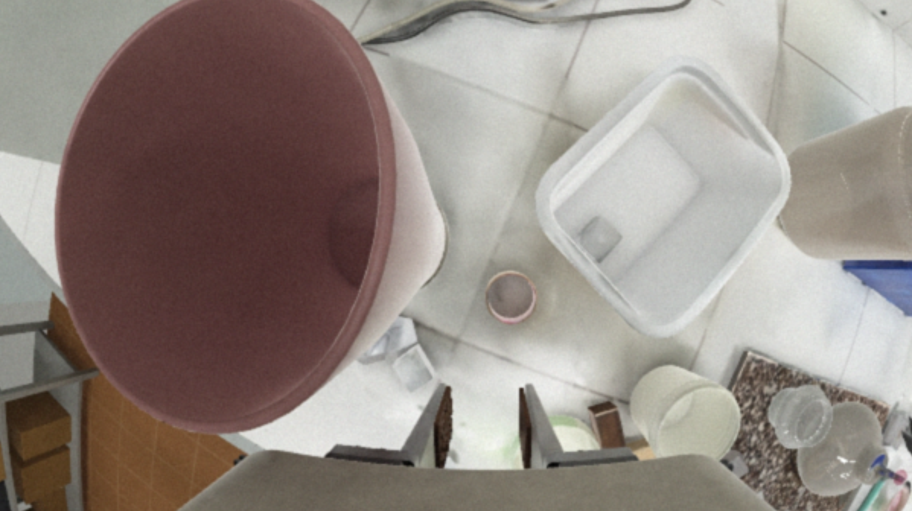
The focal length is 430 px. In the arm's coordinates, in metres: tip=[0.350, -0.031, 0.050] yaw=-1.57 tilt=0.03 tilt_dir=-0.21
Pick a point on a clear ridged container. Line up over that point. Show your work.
Clear ridged container: pixel (812, 414)
Going straight down, the gripper lands at: (486, 372)
Gap right in the image ≈ 0.239 m
Gap up in the image ≈ -0.048 m
Image right, in the arm's axes = (cos(yaw), sin(yaw)) = (cos(-1.57), sin(-1.57)) = (0.001, -1.000)
Image up, in the arm's axes = (-sin(yaw), cos(yaw)) = (1.000, 0.001)
Move = gap right × image right + gap up × image up = 0.239 × (0.001, -1.000) + (-0.048) × (1.000, 0.001) = (-0.048, -0.239) m
Goal = tip + move = (0.350, -0.031) + (-0.048, -0.239) = (0.302, -0.270) m
Length of the move = √((-0.048)² + (-0.239)²) = 0.244 m
Lined up already (within 0.02 m)? 0.244 ≥ 0.02, so no
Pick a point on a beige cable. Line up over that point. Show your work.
Beige cable: pixel (405, 20)
Going straight down, the gripper lands at: (486, 372)
Gap right in the image ≈ -0.057 m
Gap up in the image ≈ 0.236 m
Image right, in the arm's axes = (cos(yaw), sin(yaw)) = (cos(-1.57), sin(-1.57)) = (0.001, -1.000)
Image up, in the arm's axes = (-sin(yaw), cos(yaw)) = (1.000, 0.001)
Move = gap right × image right + gap up × image up = -0.057 × (0.001, -1.000) + 0.236 × (1.000, 0.001) = (0.236, 0.057) m
Goal = tip + move = (0.350, -0.031) + (0.236, 0.057) = (0.586, 0.026) m
Length of the move = √(0.236² + 0.057²) = 0.243 m
Lined up already (within 0.02 m)? 0.243 ≥ 0.02, so no
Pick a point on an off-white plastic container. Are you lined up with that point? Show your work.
Off-white plastic container: pixel (679, 420)
Going straight down, the gripper lands at: (486, 372)
Gap right in the image ≈ 0.135 m
Gap up in the image ≈ -0.043 m
Image right, in the arm's axes = (cos(yaw), sin(yaw)) = (cos(-1.57), sin(-1.57)) = (0.001, -1.000)
Image up, in the arm's axes = (-sin(yaw), cos(yaw)) = (1.000, 0.001)
Move = gap right × image right + gap up × image up = 0.135 × (0.001, -1.000) + (-0.043) × (1.000, 0.001) = (-0.043, -0.135) m
Goal = tip + move = (0.350, -0.031) + (-0.043, -0.135) = (0.307, -0.166) m
Length of the move = √((-0.043)² + (-0.135)²) = 0.142 m
Lined up (within 0.02 m)? 0.142 ≥ 0.02, so no
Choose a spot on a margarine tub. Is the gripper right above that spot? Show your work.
Margarine tub: pixel (685, 174)
Going straight down, the gripper lands at: (486, 372)
Gap right in the image ≈ 0.135 m
Gap up in the image ≈ 0.129 m
Image right, in the arm's axes = (cos(yaw), sin(yaw)) = (cos(-1.57), sin(-1.57)) = (0.001, -1.000)
Image up, in the arm's axes = (-sin(yaw), cos(yaw)) = (1.000, 0.001)
Move = gap right × image right + gap up × image up = 0.135 × (0.001, -1.000) + 0.129 × (1.000, 0.001) = (0.129, -0.135) m
Goal = tip + move = (0.350, -0.031) + (0.129, -0.135) = (0.479, -0.166) m
Length of the move = √(0.129² + (-0.135)²) = 0.187 m
Lined up (within 0.02 m)? 0.187 ≥ 0.02, so no
